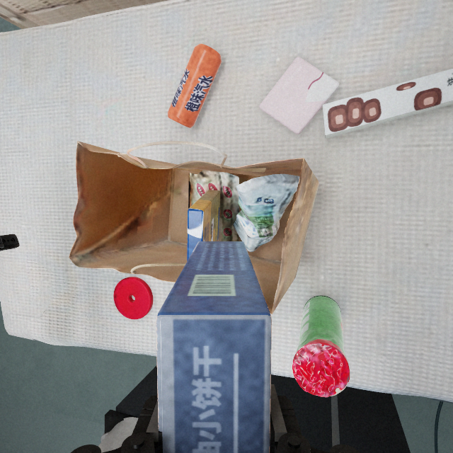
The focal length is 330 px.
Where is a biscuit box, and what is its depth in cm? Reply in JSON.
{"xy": [233, 396], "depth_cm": 13.3}
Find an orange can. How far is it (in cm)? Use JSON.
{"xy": [202, 64], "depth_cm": 57.9}
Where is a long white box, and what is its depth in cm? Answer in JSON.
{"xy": [354, 119], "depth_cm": 53.2}
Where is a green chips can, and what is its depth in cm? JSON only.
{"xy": [317, 342], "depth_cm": 41.6}
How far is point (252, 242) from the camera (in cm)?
57.7
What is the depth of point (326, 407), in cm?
120.7
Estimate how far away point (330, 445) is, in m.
1.217
